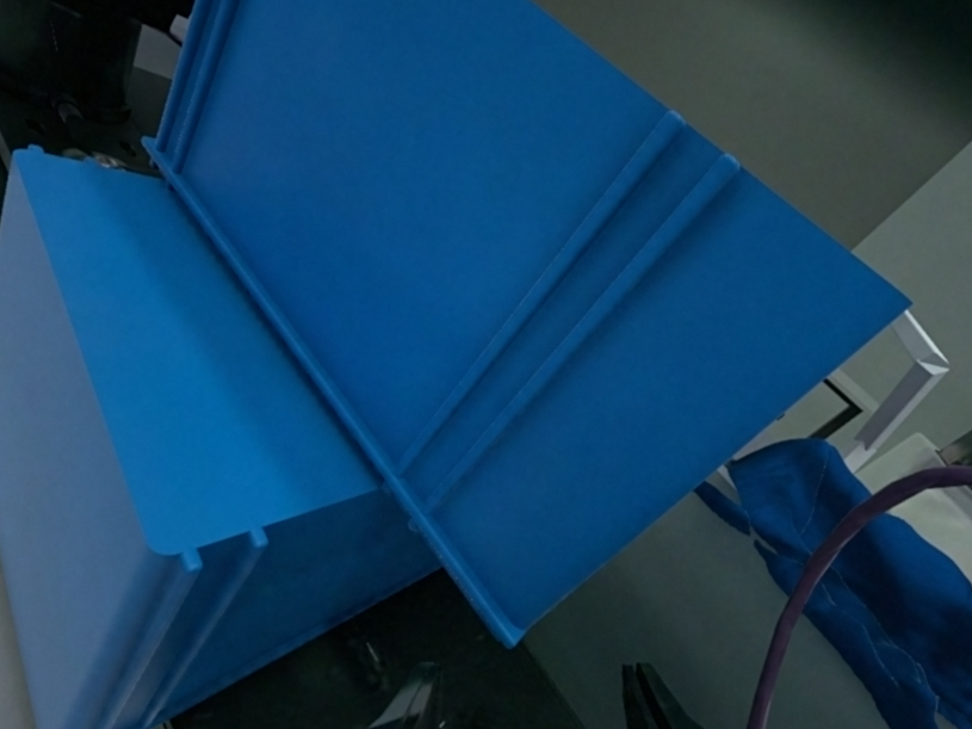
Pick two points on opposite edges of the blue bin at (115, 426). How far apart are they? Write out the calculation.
Actual size ≈ 15.5 cm
Edges: (0, 229), (248, 675)
Size in the image = √((248 - 0)² + (675 - 229)²) = 510 px
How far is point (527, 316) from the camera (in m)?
0.098
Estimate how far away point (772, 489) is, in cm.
53.5
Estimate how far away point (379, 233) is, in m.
0.118
